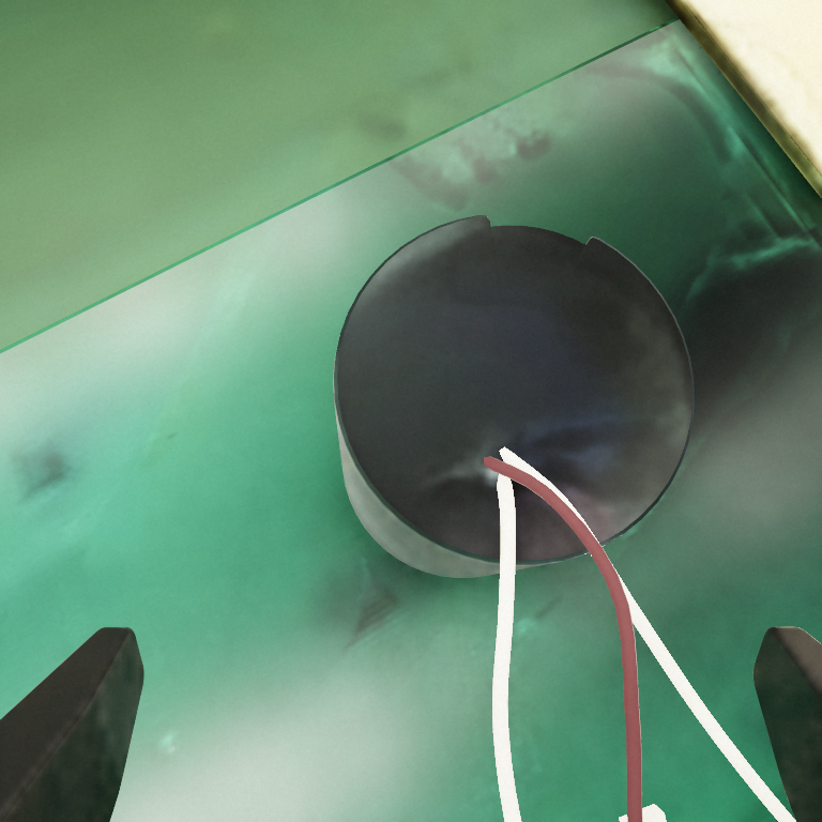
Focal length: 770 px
Horizontally, the spot at column 248, row 632 is offset from the gripper to the left.
Horizontally, the black cylinder seen at column 523, row 386 is offset from the gripper to the right.
Horizontally, the spot at column 295, row 148 is offset from the gripper to the left.
Horizontally, the spot at column 161, row 286 is offset from the gripper to the left.
